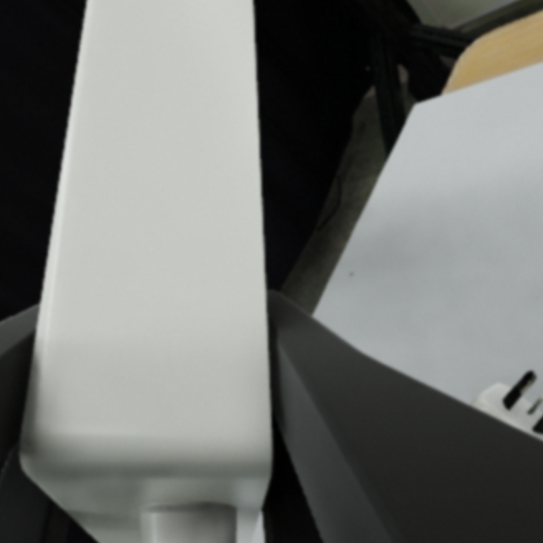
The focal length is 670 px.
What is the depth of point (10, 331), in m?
0.070
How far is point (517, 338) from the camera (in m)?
0.353
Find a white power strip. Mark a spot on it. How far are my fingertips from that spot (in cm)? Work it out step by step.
Where the fingertips would meet: at (172, 329), depth ≈ 9.7 cm
White power strip: at (169, 467), depth ≈ 6.3 cm
Ahead = object depth - fingertip depth = 6.3 - 9.7 = -3.4 cm
Right of the fingertips ≈ 0.2 cm
Down from the fingertips ≈ 0.8 cm
Straight-line distance = sqrt(ahead^2 + right^2 + down^2) = sqrt((-3.4)^2 + 0.2^2 + 0.8^2) = 3.5 cm
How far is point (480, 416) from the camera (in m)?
0.046
